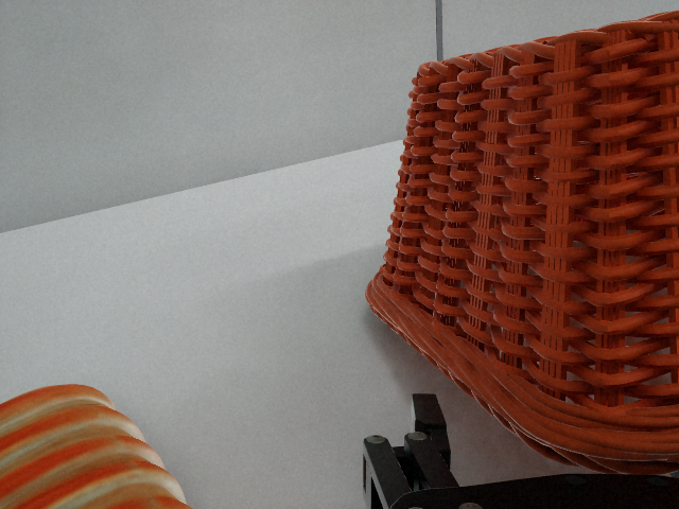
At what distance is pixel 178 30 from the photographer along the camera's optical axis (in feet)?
1.33

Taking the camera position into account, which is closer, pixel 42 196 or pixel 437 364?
pixel 437 364

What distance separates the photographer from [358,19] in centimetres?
43.4

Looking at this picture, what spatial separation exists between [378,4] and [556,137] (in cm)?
28.3

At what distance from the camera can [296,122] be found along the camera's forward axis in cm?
45.5

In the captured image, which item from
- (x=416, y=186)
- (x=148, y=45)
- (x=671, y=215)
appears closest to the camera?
(x=671, y=215)

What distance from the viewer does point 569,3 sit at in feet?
1.55

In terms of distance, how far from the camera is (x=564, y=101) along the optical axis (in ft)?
0.58

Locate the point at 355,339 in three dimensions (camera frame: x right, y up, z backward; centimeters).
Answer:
(0.7, -3.7, -31.1)

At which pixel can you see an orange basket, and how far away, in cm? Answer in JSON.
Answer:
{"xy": [617, 176], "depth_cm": 16.8}

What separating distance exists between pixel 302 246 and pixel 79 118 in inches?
6.03

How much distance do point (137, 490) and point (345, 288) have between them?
160mm

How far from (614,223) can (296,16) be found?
30.1 cm

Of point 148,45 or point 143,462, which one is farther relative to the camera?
point 148,45

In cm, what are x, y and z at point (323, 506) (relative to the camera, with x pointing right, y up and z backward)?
(-0.5, -8.4, -24.0)

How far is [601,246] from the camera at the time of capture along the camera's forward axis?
167 millimetres

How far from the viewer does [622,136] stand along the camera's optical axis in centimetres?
16.5

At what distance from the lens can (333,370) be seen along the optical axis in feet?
0.97
